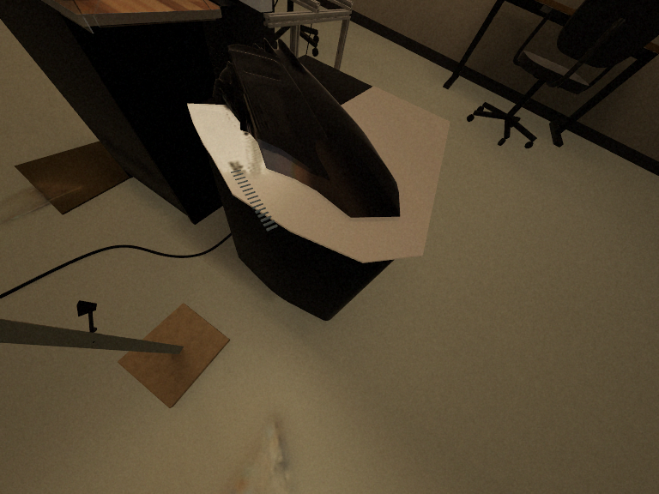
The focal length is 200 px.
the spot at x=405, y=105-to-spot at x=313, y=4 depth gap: 83 millimeters
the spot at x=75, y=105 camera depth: 537 millimeters
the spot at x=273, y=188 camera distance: 253 millimeters
